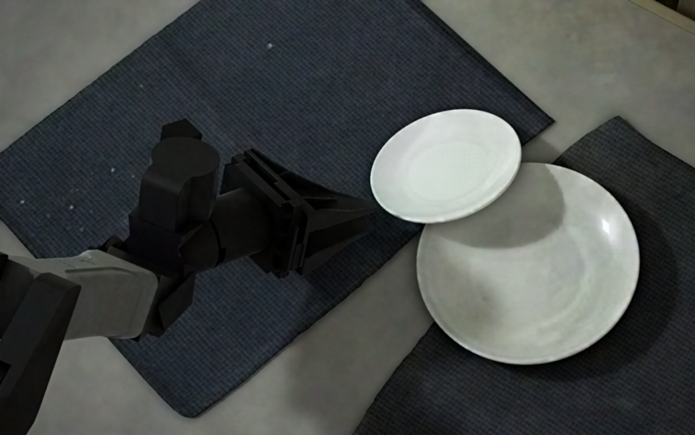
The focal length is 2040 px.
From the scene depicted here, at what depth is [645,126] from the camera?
186.7 cm

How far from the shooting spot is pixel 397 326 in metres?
1.80

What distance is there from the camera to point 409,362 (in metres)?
1.78

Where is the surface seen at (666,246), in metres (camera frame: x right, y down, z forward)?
(0.283, 0.025, 1.809)

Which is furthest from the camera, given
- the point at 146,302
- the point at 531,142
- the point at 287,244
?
the point at 531,142

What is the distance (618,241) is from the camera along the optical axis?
1.79 meters

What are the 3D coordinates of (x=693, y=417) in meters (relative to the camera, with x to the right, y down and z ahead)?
(0.294, 0.170, 1.735)

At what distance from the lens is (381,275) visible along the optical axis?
1.82 metres

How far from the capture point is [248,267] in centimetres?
183.7

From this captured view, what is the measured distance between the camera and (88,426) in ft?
5.86

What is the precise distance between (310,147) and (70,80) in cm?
24.6

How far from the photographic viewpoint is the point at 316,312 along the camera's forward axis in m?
1.81

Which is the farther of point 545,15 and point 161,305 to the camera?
point 545,15

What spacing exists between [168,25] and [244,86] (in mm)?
103

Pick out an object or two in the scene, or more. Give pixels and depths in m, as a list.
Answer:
- small white plate [436,176]: 1.838 m
- large white plate [583,267]: 1.800 m

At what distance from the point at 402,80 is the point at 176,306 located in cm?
37.7

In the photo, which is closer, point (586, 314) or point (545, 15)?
point (586, 314)

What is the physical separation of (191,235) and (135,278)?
94mm
